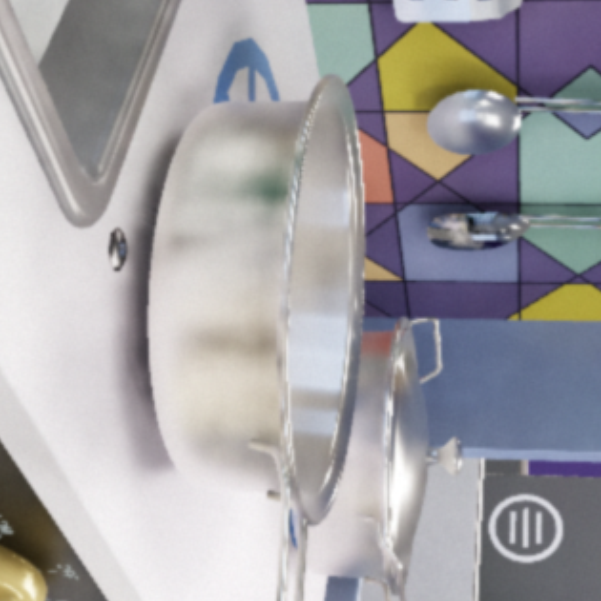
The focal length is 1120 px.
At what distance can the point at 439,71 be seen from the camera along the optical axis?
16.02 inches

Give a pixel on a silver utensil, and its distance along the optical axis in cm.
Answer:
[462,229], 45.5 cm

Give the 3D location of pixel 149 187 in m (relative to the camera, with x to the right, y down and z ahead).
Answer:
(-0.032, -0.024, 0.242)

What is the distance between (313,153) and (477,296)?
242 mm

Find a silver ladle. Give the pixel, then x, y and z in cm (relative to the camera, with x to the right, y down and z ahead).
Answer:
[481, 119], at (6.6, -6.6, 39.9)

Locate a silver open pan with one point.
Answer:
(254,166)

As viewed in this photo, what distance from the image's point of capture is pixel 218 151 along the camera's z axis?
226 millimetres

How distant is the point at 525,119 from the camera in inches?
16.48

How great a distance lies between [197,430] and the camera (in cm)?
22.6

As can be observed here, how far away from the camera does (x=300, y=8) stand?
38.3cm

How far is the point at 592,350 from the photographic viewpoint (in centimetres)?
49.9

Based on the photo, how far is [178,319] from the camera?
217 millimetres

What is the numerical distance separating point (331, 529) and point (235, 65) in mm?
160

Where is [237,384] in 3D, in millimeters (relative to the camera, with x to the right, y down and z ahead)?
(-12, 16, 218)

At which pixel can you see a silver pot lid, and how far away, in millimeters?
(414, 455), 388 millimeters

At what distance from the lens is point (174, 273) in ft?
0.712
